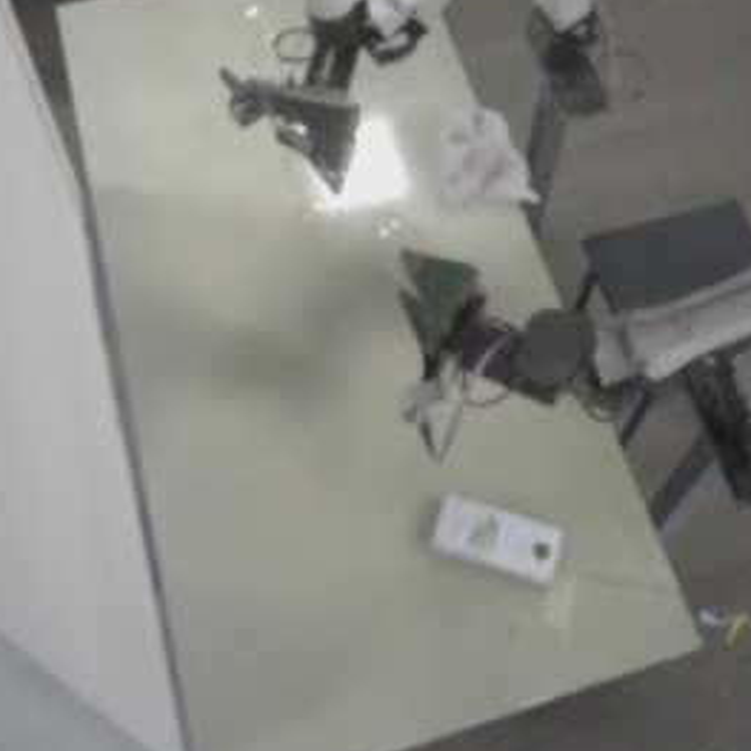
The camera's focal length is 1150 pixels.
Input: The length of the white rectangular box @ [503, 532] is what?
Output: Approximately 0.14 m.
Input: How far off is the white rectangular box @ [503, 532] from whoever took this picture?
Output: Approximately 1.37 m.
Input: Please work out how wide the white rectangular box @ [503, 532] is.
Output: Approximately 0.07 m.
